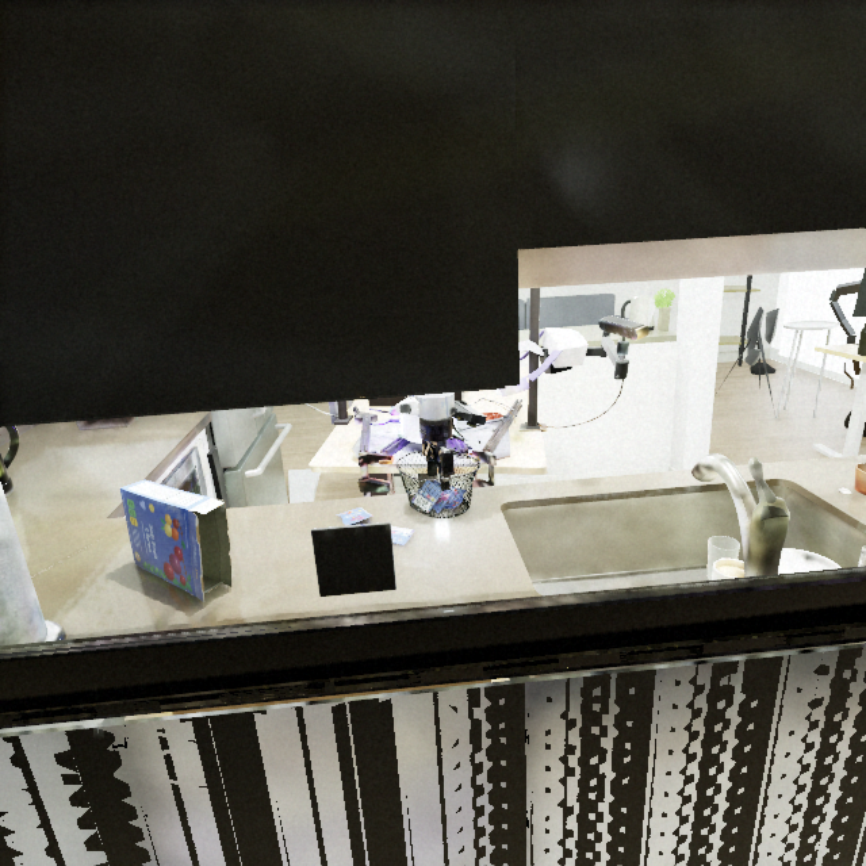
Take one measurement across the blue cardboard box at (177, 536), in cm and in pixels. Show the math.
True size: about 19.6 cm
Edge pixels: (171, 487), (184, 589)
Apparent size = sqrt((184 - 171)^2 + (589 - 487)^2) = 103 px
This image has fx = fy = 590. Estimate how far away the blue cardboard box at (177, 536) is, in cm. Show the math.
Distance = focal length * true size / apparent size = 590 * 19.6 / 103 = 112.3 cm
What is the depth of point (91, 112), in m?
0.601
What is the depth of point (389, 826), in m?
0.970
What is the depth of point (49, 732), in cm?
86.6
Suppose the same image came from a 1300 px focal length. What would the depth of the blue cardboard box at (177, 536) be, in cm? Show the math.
Distance = focal length * true size / apparent size = 1300 * 19.6 / 103 = 247.4 cm
